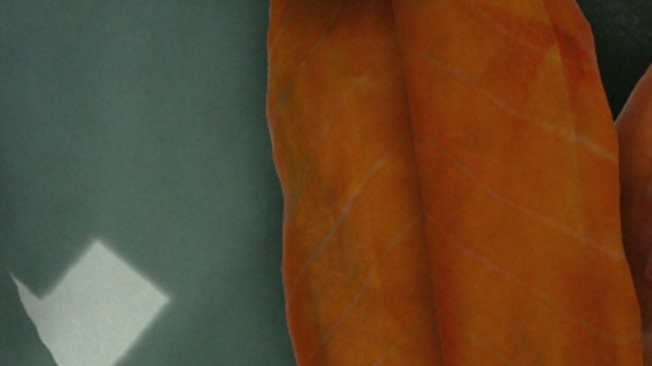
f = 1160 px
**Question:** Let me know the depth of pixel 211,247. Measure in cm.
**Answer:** 13.9 centimeters

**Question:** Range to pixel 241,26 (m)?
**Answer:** 0.140 meters

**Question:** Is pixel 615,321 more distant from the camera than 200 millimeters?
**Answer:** No

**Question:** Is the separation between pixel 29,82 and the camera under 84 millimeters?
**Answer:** No

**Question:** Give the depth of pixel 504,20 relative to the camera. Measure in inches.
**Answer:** 4.4 inches

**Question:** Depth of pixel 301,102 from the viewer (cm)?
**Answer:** 12.2 centimeters

